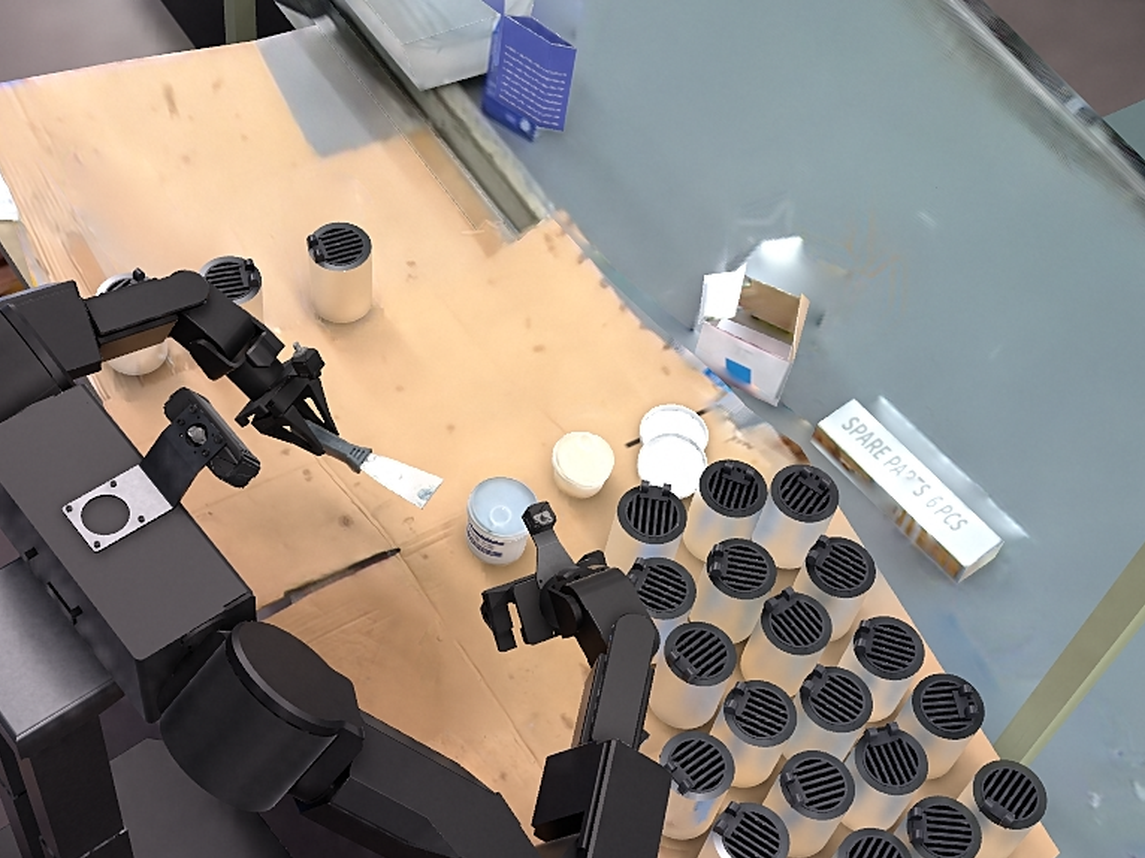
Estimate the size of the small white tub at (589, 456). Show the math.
Real size ≈ 8.2 cm
Edges: (583, 432), (583, 497)
Apparent size = 497 − 432 = 65 px
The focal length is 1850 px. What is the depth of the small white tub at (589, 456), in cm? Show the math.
Distance = focal length × real size ÷ apparent size = 1850 × 8.2 ÷ 65 = 233.4 cm
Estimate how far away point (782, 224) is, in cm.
266.3
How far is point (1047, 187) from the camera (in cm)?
274.6
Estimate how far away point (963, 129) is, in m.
2.79
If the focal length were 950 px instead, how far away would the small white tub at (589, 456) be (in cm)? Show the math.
Distance = focal length × real size ÷ apparent size = 950 × 8.2 ÷ 65 = 119.8 cm
